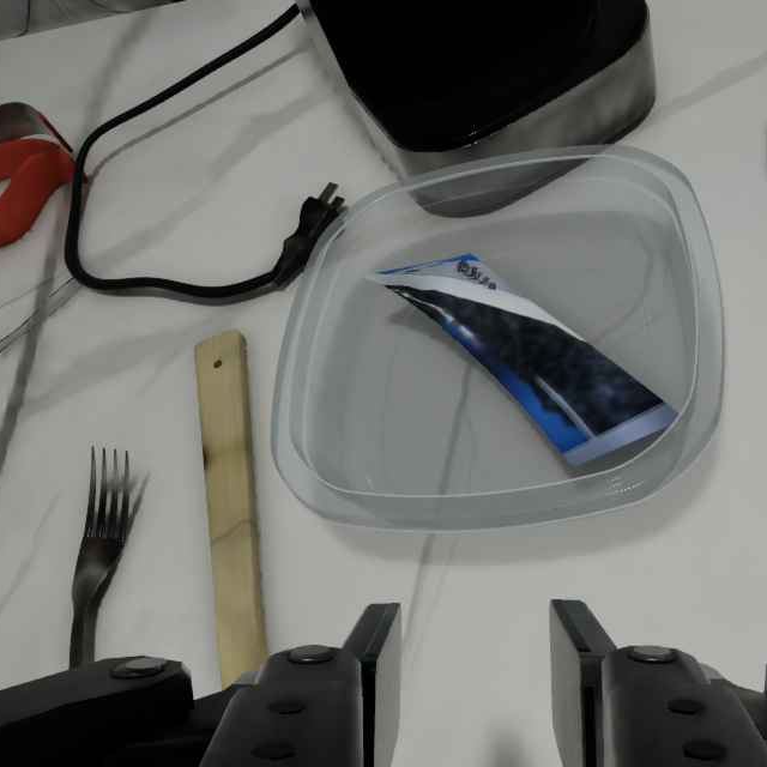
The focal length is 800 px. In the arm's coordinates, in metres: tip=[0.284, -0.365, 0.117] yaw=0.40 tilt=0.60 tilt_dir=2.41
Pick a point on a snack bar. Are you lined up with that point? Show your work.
Snack bar: pixel (583, 376)
Where the gripper would land if lowered straight down: below the image
Gap right in the image ~ 0.009 m
Gap up in the image ~ 0.137 m
Image right, in the arm's axes = (cos(yaw), sin(yaw)) = (cos(0.40), sin(0.40)) = (0.921, 0.389)
Image up, in the arm's axes = (-sin(yaw), cos(yaw)) = (-0.389, 0.921)
Move = gap right * image right + gap up * image up = 0.009 * (0.921, 0.389) + 0.137 * (-0.389, 0.921) = (-0.045, 0.130) m
New position = tip + move = (0.284, -0.365) + (-0.045, 0.130) = (0.239, -0.235) m
Length of the move = sqrt((-0.045)**2 + 0.130**2) = 0.138 m
Lined up (within 0.02 m)? 0.138 >= 0.02, so no
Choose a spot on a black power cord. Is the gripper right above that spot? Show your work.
Black power cord: pixel (287, 264)
Where the gripper would land if lowered straight down: below the image
Gap right in the image ~ -0.136 m
Gap up in the image ~ 0.239 m
Image right, in the arm's axes = (cos(yaw), sin(yaw)) = (cos(0.40), sin(0.40)) = (0.921, 0.389)
Image up, in the arm's axes = (-sin(yaw), cos(yaw)) = (-0.389, 0.921)
Move = gap right * image right + gap up * image up = -0.136 * (0.921, 0.389) + 0.239 * (-0.389, 0.921) = (-0.218, 0.167) m
New position = tip + move = (0.284, -0.365) + (-0.218, 0.167) = (0.066, -0.198) m
Length of the move = sqrt((-0.218)**2 + 0.167**2) = 0.275 m
Lined up (within 0.02 m)? 0.275 >= 0.02, so no
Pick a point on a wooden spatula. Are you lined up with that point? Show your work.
Wooden spatula: pixel (242, 630)
Where the gripper would land if lowered straight down: below the image
Gap right in the image ~ -0.127 m
Gap up in the image ~ 0.053 m
Image right, in the arm's axes = (cos(yaw), sin(yaw)) = (cos(0.40), sin(0.40)) = (0.921, 0.389)
Image up, in the arm's axes = (-sin(yaw), cos(yaw)) = (-0.389, 0.921)
Move = gap right * image right + gap up * image up = -0.127 * (0.921, 0.389) + 0.053 * (-0.389, 0.921) = (-0.138, -0.001) m
New position = tip + move = (0.284, -0.365) + (-0.138, -0.001) = (0.146, -0.366) m
Length of the move = sqrt((-0.138)**2 + (-0.001)**2) = 0.138 m
Lined up (within 0.02 m)? 0.138 >= 0.02, so no
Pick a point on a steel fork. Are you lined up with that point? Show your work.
Steel fork: pixel (96, 551)
Where the gripper would land if lowered straight down: below the image
Gap right in the image ~ -0.210 m
Gap up in the image ~ 0.096 m
Image right, in the arm's axes = (cos(yaw), sin(yaw)) = (cos(0.40), sin(0.40)) = (0.921, 0.389)
Image up, in the arm's axes = (-sin(yaw), cos(yaw)) = (-0.389, 0.921)
Move = gap right * image right + gap up * image up = -0.210 * (0.921, 0.389) + 0.096 * (-0.389, 0.921) = (-0.231, 0.007) m
New position = tip + move = (0.284, -0.365) + (-0.231, 0.007) = (0.053, -0.358) m
Length of the move = sqrt((-0.231)**2 + 0.007**2) = 0.231 m
Lined up (within 0.02 m)? 0.231 >= 0.02, so no
